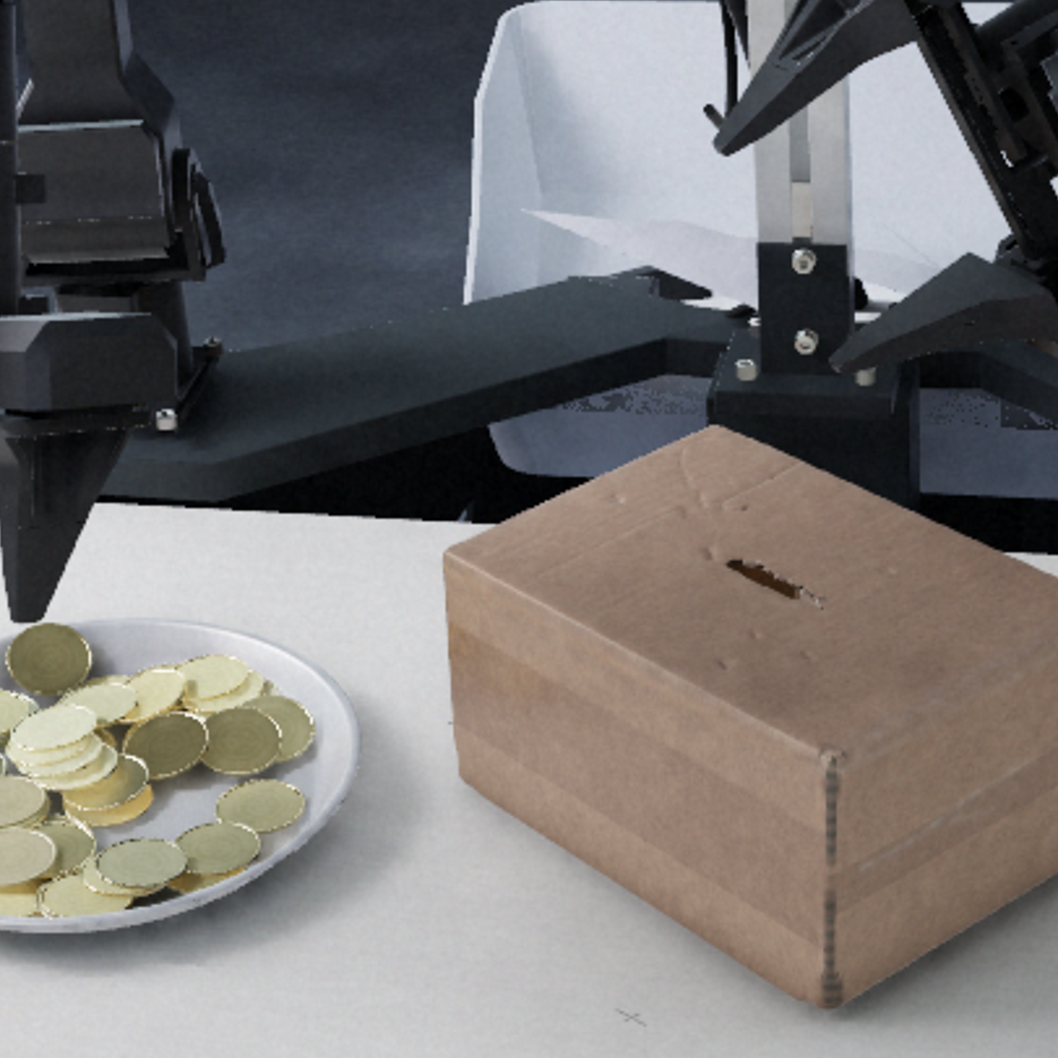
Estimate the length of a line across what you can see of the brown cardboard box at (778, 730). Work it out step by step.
Actual span ≈ 16.6 cm
Edge pixels: (661, 911), (919, 513)
Span in the image = √((919 − 661)² + (911 − 513)²) = 474 px
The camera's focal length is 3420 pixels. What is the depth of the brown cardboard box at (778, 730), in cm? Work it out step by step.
Distance from the camera = focal length × actual span / span in the image = 3420 × 16.6 / 474 = 119.8 cm
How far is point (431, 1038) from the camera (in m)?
1.141
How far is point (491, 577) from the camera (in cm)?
119.9
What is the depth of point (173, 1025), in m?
1.161
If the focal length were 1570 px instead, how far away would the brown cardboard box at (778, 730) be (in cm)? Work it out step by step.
Distance from the camera = focal length × actual span / span in the image = 1570 × 16.6 / 474 = 55.0 cm
